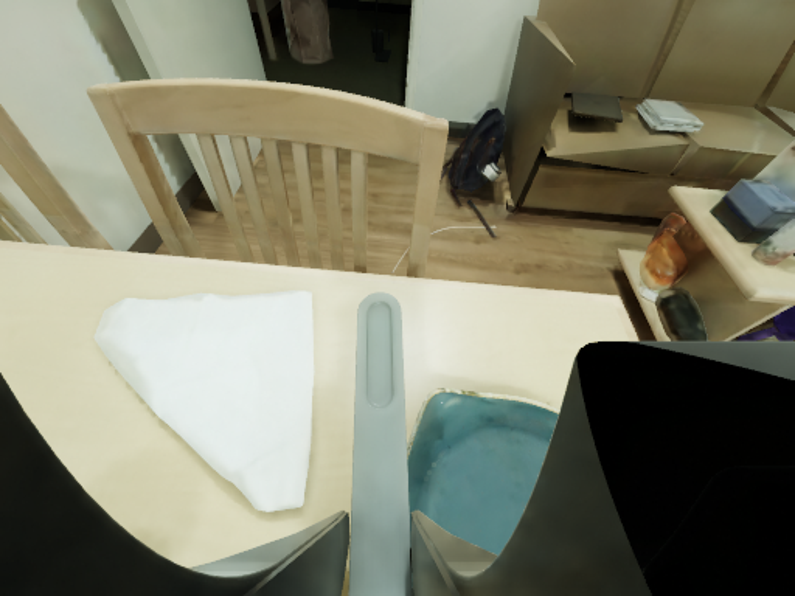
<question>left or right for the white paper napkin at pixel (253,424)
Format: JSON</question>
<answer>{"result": "left"}</answer>
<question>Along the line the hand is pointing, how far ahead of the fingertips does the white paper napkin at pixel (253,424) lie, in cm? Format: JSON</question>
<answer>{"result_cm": 13.4}</answer>
